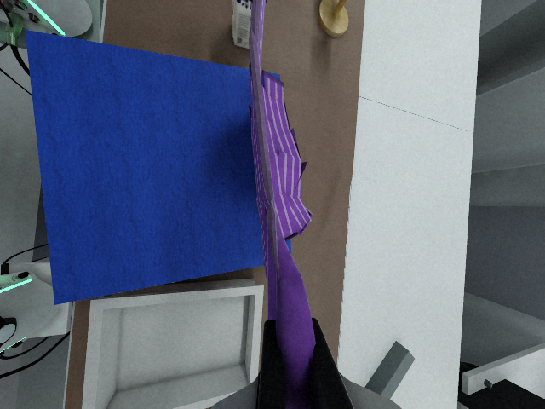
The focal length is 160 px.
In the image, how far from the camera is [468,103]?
0.869 meters

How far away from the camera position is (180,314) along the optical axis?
45.8 cm

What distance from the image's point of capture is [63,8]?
42.0cm

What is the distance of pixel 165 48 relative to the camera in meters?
0.446

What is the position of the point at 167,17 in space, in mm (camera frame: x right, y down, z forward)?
(-286, -509, 447)

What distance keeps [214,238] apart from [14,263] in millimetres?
580

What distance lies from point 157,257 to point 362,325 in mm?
777

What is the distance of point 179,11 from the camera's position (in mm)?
456

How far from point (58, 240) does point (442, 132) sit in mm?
1394

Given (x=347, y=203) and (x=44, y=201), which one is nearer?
(x=44, y=201)

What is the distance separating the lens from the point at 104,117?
32.6cm

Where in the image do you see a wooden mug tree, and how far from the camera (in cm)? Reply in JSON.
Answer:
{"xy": [327, 11], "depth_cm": 58.2}

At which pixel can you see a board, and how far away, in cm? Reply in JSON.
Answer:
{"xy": [151, 210], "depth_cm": 35.1}

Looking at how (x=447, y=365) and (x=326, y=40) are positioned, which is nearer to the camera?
(x=326, y=40)

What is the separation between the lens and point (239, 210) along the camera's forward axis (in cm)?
40.8

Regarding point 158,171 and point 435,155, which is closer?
point 158,171

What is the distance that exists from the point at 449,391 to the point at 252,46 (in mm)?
1564

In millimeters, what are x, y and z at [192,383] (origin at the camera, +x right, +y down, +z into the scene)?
(-218, 482, 444)

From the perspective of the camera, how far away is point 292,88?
559 mm
